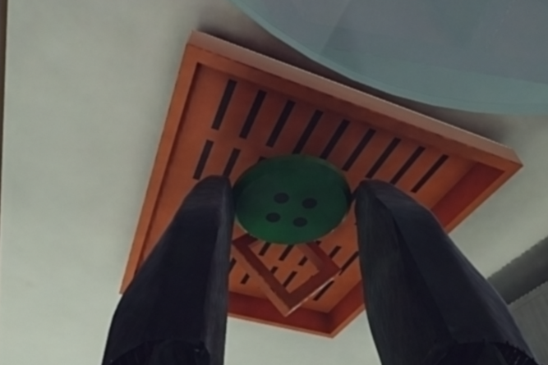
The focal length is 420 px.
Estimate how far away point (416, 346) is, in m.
0.06
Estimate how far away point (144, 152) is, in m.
0.13
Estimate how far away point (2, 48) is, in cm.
10.6
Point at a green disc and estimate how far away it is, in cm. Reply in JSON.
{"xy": [299, 202], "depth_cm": 10.1}
